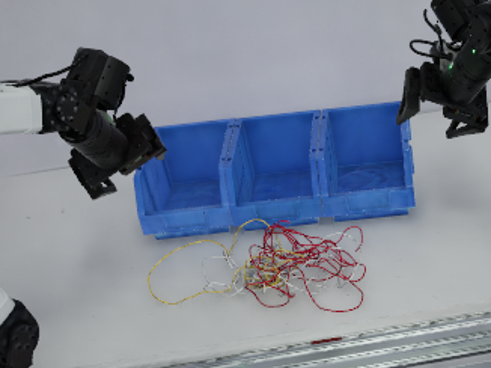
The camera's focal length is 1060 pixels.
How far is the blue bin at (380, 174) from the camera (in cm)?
171.8
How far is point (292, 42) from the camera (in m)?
2.00
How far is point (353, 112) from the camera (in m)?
1.89
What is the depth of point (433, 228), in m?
1.73
